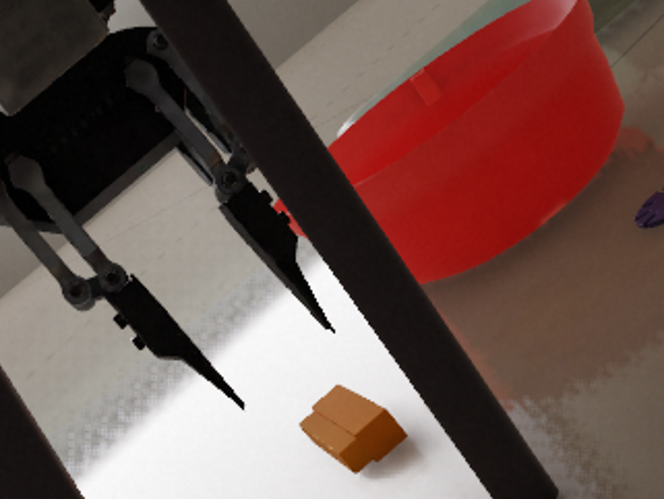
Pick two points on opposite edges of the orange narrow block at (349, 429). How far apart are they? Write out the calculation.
Actual size ≈ 2.6 cm
Edges: (326, 453), (376, 403)
Size in the image = √((376 - 326)² + (453 - 403)²) = 71 px
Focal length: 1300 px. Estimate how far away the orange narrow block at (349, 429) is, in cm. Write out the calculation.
Distance from the camera = focal length × actual size / size in the image = 1300 × 2.6 / 71 = 47.6 cm
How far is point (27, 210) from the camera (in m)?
0.450
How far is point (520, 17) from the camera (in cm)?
62.6
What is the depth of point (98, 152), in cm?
45.1
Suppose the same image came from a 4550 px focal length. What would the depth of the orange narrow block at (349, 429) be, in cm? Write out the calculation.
Distance from the camera = focal length × actual size / size in the image = 4550 × 2.6 / 71 = 166.6 cm
